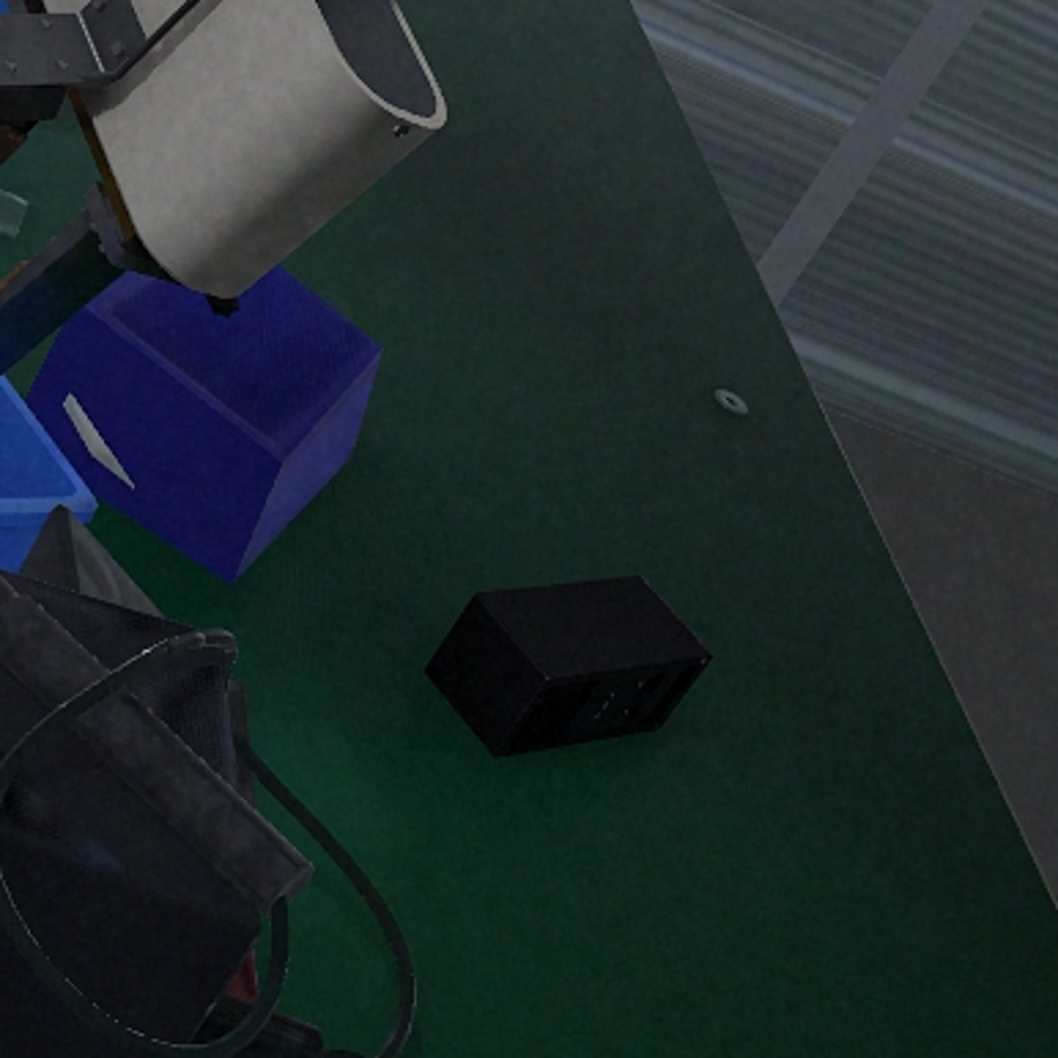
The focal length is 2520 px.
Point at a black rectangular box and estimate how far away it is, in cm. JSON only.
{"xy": [612, 667], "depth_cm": 89.3}
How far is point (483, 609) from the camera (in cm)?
88.7
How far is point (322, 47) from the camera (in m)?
0.672
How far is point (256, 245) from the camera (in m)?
0.706
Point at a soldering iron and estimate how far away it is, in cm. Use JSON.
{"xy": [220, 845], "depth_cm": 63.1}
